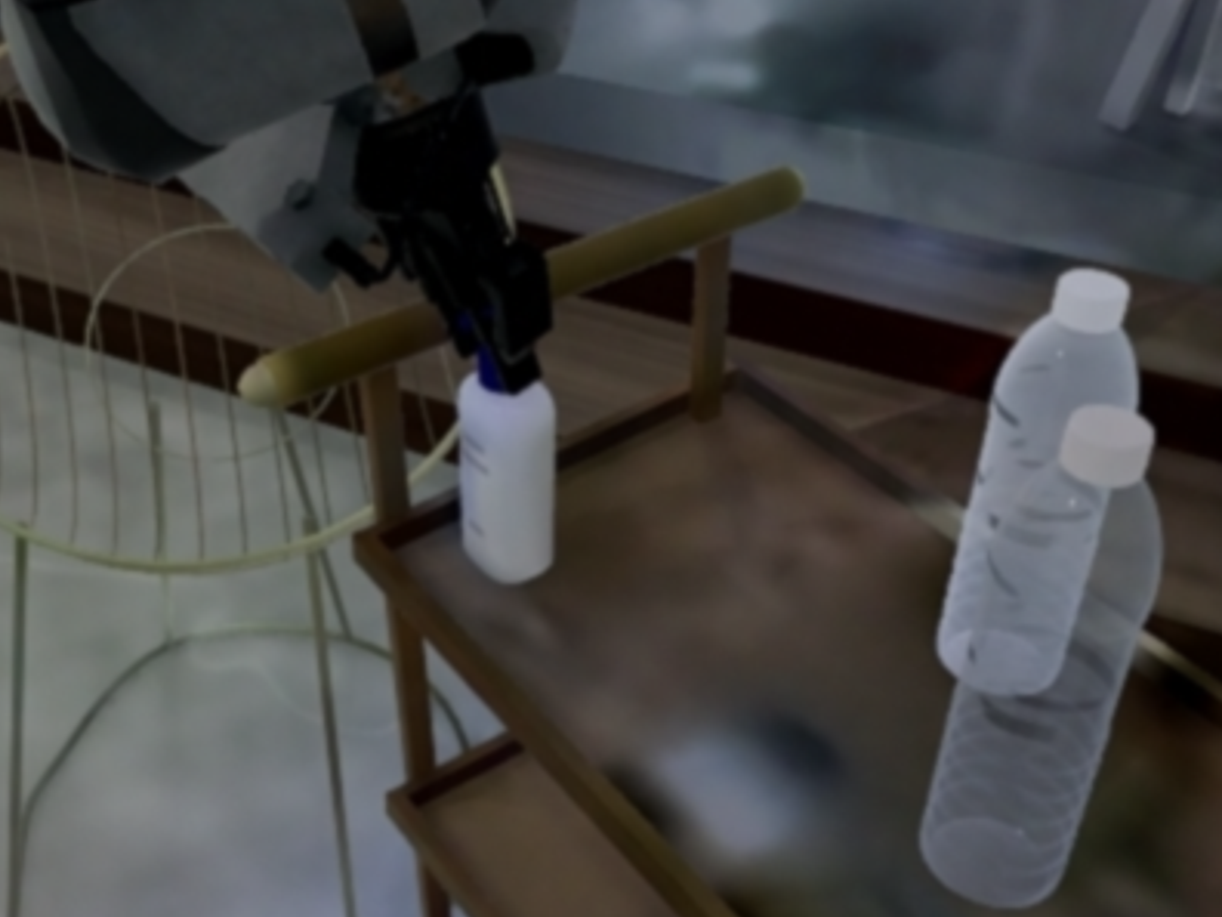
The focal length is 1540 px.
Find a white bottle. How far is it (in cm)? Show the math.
Position in the image: (523, 430)
Opposite edges: (460, 463), (554, 463)
Size in pixels = 554 - 460 = 94 px
Physical size: about 5.2 cm
Distance = focal length * physical size / size in pixels = 1540 * 5.2 / 94 = 85.2 cm
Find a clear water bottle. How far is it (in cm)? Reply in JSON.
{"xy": [1044, 705], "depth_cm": 60.9}
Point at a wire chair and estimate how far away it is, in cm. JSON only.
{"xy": [313, 557], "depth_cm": 129.3}
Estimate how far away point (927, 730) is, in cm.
77.2
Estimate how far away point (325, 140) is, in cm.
63.5
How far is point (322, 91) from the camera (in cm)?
54.4
